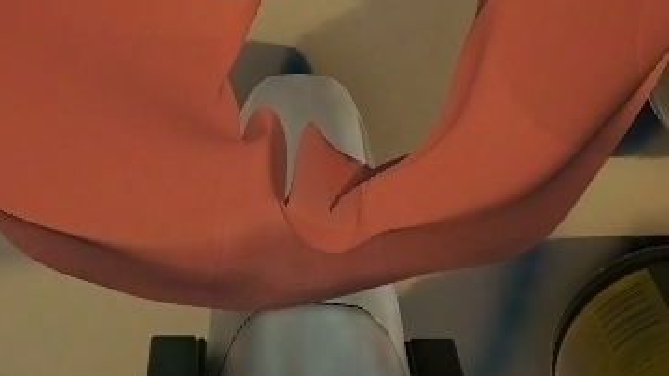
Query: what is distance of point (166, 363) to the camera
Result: roughly 17.3 centimetres
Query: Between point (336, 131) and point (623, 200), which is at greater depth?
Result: point (623, 200)
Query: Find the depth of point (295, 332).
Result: roughly 15.5 centimetres
